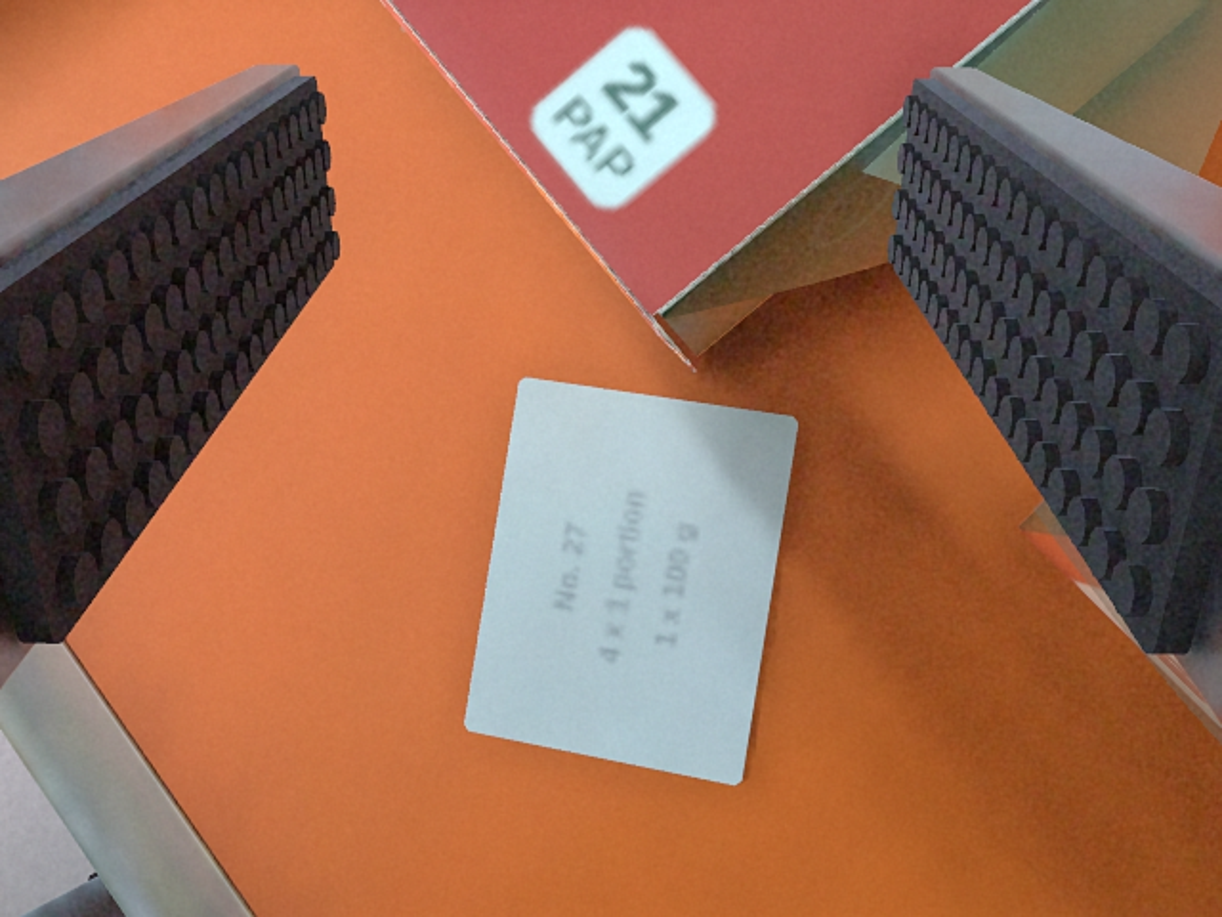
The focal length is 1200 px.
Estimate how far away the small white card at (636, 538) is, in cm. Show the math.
Real size ~ 6.2 cm
Edge pixels: (602, 758), (659, 397)
Size in the image = sqrt((659 - 602)**2 + (758 - 397)**2) = 365 px
Distance = focal length * real size / size in the image = 1200 * 6.2 / 365 = 20.4 cm
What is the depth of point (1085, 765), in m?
0.190
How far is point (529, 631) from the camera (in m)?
0.205
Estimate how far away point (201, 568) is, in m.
0.218
